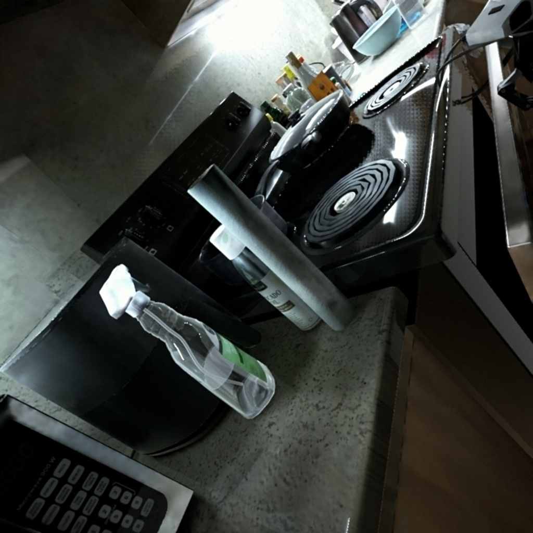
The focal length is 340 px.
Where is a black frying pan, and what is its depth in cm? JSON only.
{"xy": [317, 148], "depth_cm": 87.0}
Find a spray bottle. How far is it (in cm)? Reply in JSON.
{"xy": [234, 367], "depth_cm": 44.8}
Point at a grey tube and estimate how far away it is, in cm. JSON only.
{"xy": [276, 259], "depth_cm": 41.2}
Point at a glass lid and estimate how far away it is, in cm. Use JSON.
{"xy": [303, 124], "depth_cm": 89.5}
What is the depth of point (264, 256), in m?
0.412
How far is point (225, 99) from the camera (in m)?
1.117
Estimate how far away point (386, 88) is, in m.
0.876
